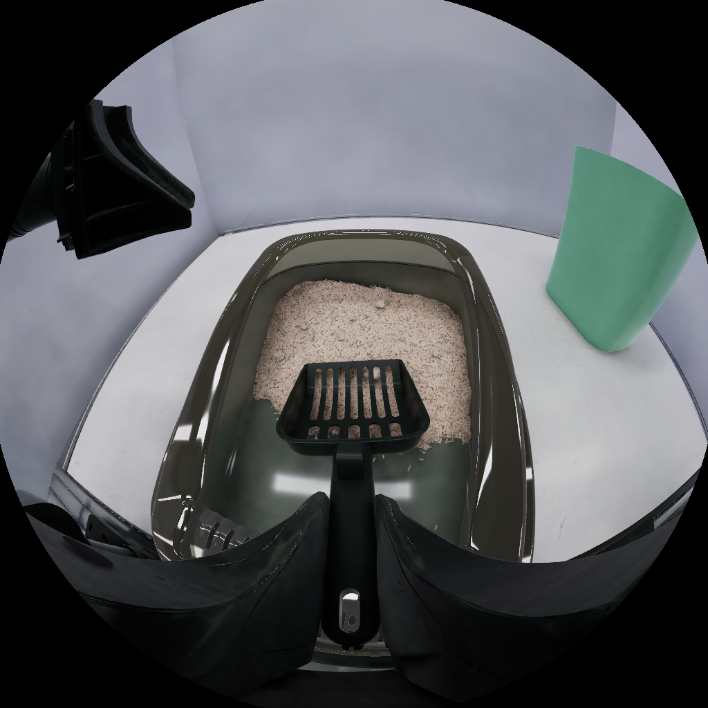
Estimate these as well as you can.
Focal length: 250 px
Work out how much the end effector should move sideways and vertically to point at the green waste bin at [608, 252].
Right 327mm and up 138mm.
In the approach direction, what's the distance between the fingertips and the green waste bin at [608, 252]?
~157mm.
